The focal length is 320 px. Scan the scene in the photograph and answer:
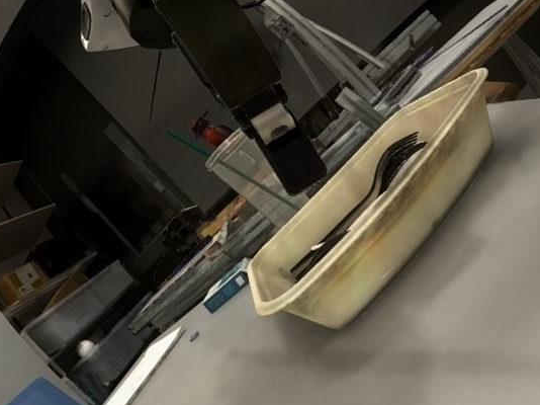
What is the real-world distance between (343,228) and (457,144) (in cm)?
13.7

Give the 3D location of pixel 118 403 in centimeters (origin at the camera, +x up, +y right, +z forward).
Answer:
(-29.9, -21.8, 36.4)

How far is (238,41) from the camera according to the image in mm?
113

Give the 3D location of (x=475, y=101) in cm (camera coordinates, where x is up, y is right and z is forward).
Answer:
(6.5, 13.3, 16.7)

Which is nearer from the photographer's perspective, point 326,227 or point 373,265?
point 373,265

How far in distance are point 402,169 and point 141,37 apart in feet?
0.797

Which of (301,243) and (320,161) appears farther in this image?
(301,243)

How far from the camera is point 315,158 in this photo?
5.77 inches

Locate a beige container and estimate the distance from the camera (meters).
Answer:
[410, 203], 0.162 meters

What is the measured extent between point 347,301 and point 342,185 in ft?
0.483

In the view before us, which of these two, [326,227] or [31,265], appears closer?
[326,227]

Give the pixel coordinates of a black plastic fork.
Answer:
[394, 148]

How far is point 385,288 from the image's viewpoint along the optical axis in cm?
17.3

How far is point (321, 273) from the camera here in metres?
0.143

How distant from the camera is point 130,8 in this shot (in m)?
0.139

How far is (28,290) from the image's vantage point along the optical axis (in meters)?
1.365

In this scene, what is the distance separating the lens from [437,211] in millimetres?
173

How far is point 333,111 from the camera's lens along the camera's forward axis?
0.772m

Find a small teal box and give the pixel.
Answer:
(222, 293)

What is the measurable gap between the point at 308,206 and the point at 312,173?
14.6cm
